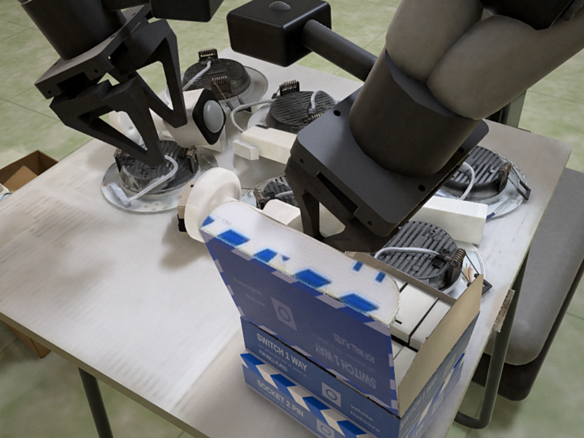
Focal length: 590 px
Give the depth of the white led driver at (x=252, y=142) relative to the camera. About 56.9 cm
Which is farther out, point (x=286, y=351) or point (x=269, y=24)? Point (x=286, y=351)
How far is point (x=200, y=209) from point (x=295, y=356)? About 18.0 cm
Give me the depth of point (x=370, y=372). About 29.6 cm
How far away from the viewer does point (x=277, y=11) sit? About 30.5 cm
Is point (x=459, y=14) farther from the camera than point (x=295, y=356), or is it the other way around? Point (x=295, y=356)
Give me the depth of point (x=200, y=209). About 48.9 cm
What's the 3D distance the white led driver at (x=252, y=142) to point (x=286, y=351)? About 26.4 cm
